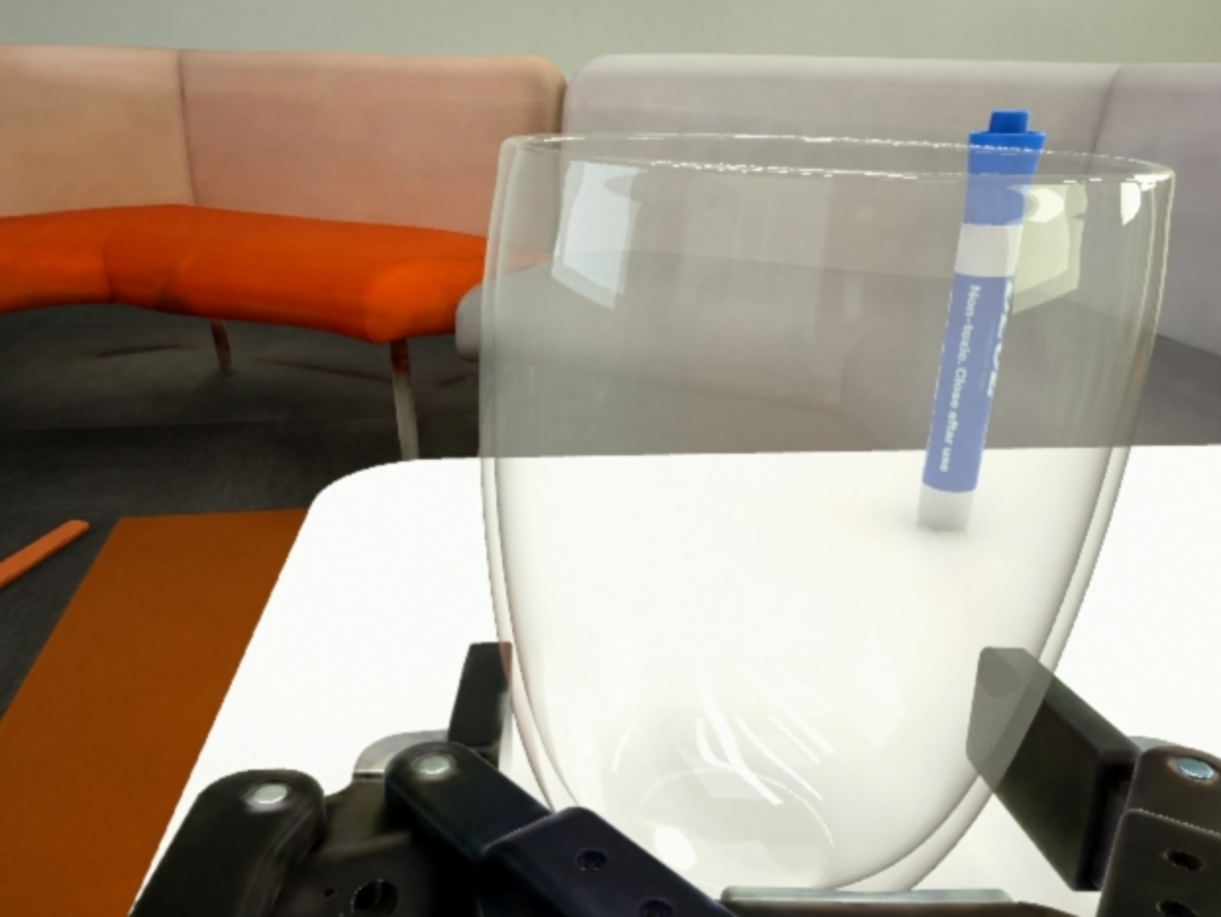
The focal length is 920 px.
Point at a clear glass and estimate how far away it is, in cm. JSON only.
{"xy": [837, 529], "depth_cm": 9.4}
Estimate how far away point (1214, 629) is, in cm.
24.2
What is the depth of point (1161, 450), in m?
0.368
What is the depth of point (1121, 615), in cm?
24.7
